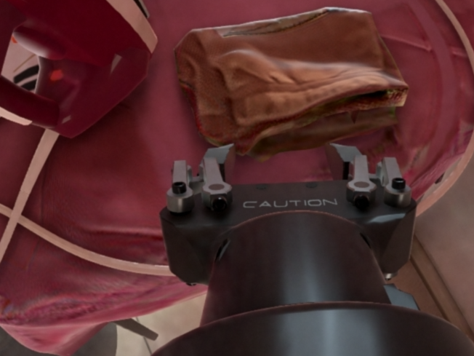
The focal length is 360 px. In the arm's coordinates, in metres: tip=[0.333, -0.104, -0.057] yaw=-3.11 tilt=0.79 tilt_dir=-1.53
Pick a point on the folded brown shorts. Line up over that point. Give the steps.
Folded brown shorts: at (312, 84)
Where the gripper would land: (280, 151)
Offset right in the image ≈ 0.023 m
Offset up in the image ≈ 0.041 m
Image right, in the arm's axes = (cos(yaw), sin(yaw)) = (cos(-3.11), sin(-3.11)) = (-1.000, -0.032)
Image up, in the arm's axes = (-sin(yaw), cos(yaw)) = (0.032, -1.000)
Move = offset right * image right + offset up * image up = 0.023 * (-1.000, -0.032) + 0.041 * (0.032, -1.000) = (-0.022, -0.042) m
Goal = tip + move = (0.333, -0.104) + (-0.022, -0.042) = (0.311, -0.146) m
Distance to move = sqrt((-0.022)^2 + (-0.042)^2) = 0.047 m
Lined up before moving (within 0.02 m)? 0.047 >= 0.02, so no
